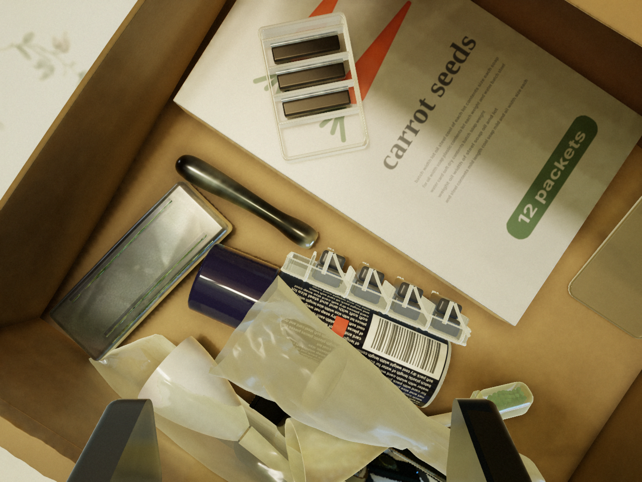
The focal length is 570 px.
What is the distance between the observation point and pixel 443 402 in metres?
0.295

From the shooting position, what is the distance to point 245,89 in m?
0.259

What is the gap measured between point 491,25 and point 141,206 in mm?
190

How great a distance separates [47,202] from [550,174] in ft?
0.714

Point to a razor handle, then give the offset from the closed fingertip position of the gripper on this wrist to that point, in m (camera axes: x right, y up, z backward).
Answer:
(184, 164), offset (-0.063, 0.073, -0.163)

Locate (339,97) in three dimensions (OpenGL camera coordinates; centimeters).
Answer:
(0.8, 6.3, -25.1)

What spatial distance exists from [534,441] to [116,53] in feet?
0.876

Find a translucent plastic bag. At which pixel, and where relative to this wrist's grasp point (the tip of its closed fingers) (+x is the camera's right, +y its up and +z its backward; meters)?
(265, 353), offset (-0.019, -0.008, -0.112)

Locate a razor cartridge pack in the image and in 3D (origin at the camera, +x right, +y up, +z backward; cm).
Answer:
(372,293), at (2.3, -2.3, -25.2)

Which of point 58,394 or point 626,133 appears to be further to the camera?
point 626,133

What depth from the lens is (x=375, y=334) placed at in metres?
0.258

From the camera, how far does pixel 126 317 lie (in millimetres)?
273

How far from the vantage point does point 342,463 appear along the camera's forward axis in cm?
24.2

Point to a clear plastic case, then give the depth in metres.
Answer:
[284, 50], 0.250 metres

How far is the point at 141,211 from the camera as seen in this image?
0.290 meters

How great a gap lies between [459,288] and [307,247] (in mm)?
75

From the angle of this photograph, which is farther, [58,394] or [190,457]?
[190,457]

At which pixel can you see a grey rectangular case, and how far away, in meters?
(185, 239), 0.272 meters

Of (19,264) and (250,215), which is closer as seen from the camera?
(19,264)

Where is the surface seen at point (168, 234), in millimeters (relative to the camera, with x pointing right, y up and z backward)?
(-73, 3, -272)

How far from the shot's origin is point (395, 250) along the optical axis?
0.284 m

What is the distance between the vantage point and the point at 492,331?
0.963 ft
